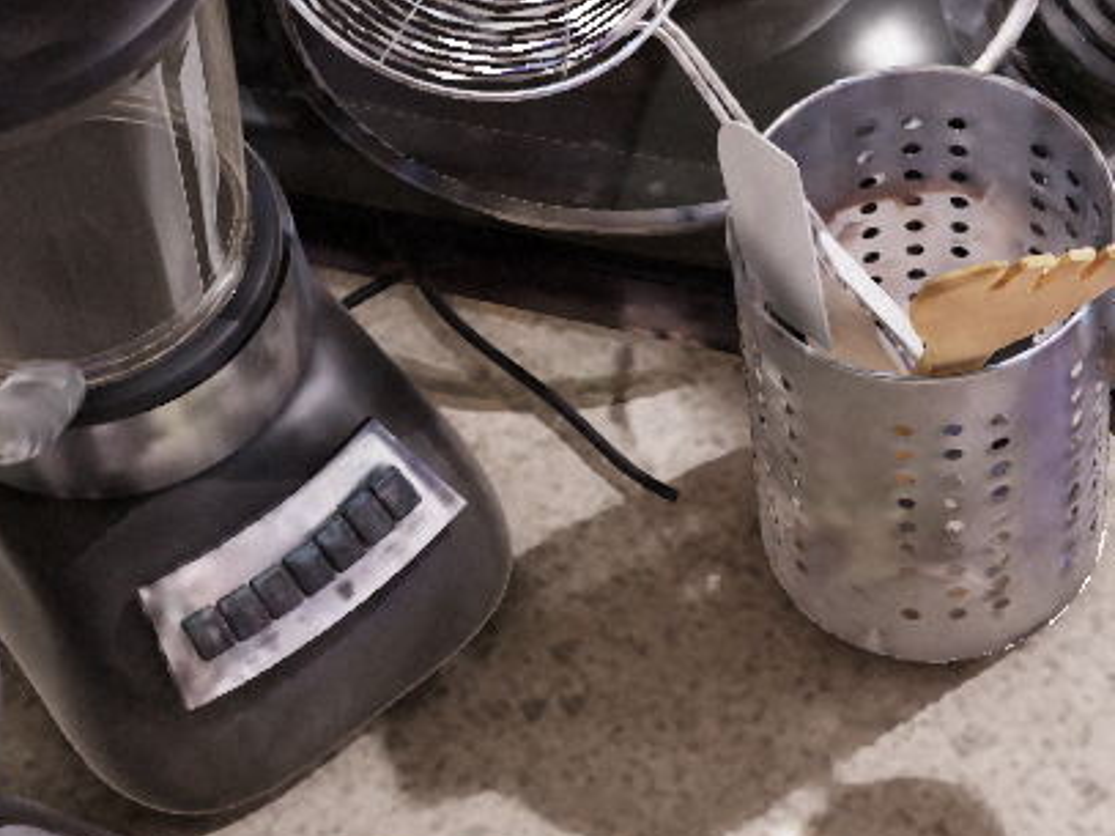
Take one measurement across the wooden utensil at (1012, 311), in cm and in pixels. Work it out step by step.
Real size ≈ 5.2 cm
Edge pixels: (910, 326), (1092, 300)
Size in the image = sqrt((1092 - 910)^2 + (326 - 300)^2) = 184 px
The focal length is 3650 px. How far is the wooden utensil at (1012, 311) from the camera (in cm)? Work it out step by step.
Distance = focal length * real size / size in the image = 3650 * 5.2 / 184 = 103.2 cm
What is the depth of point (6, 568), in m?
1.236
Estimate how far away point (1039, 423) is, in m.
1.128
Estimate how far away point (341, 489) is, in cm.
121.0
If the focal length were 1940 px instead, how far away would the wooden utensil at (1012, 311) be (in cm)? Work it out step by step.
Distance = focal length * real size / size in the image = 1940 * 5.2 / 184 = 54.8 cm
